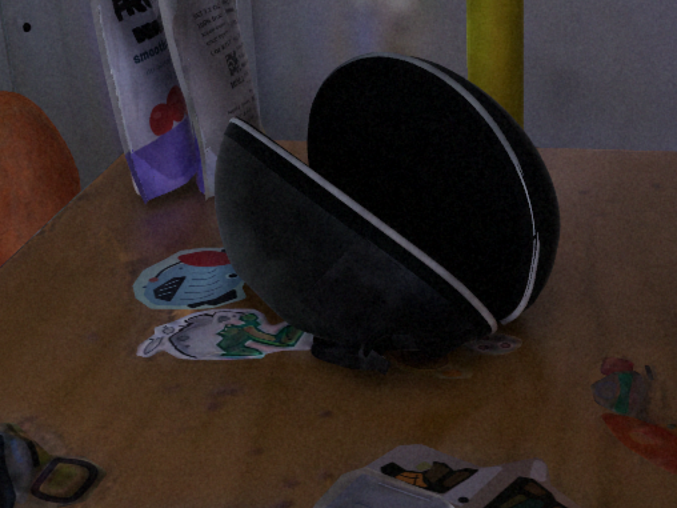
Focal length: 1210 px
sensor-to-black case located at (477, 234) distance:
47.3 centimetres
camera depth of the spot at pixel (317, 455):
37.2 centimetres
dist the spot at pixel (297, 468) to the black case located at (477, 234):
14.5 centimetres
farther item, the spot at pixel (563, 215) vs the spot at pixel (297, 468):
the spot at pixel (563, 215)
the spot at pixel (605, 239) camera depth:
50.0 centimetres
